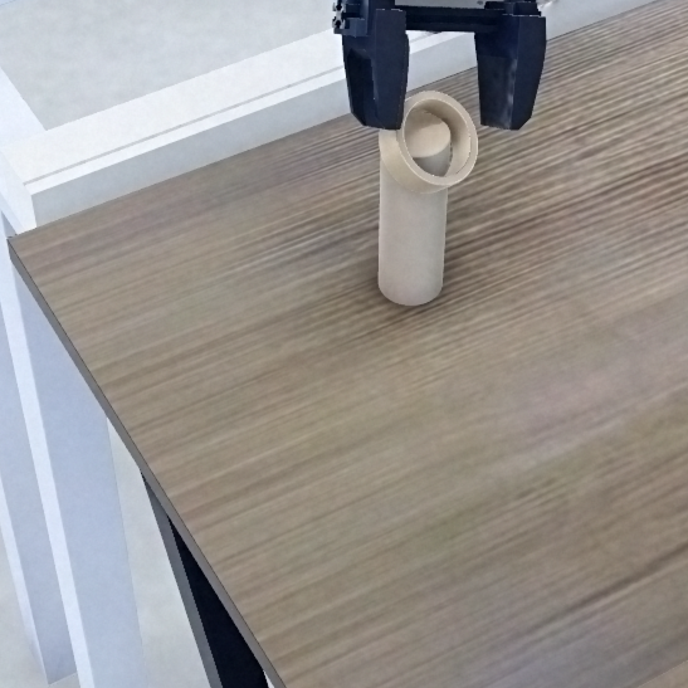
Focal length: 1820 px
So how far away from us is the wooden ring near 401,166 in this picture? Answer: Approximately 29.5 inches.
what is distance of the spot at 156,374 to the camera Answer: Approximately 31.4 inches.
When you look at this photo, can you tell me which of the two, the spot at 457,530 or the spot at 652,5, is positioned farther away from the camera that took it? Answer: The spot at 652,5.
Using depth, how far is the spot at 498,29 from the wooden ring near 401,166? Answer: Approximately 3.0 inches.
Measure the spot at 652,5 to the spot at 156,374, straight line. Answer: Approximately 14.3 inches.
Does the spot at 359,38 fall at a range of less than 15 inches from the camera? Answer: No.
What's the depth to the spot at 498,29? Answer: Approximately 30.3 inches.
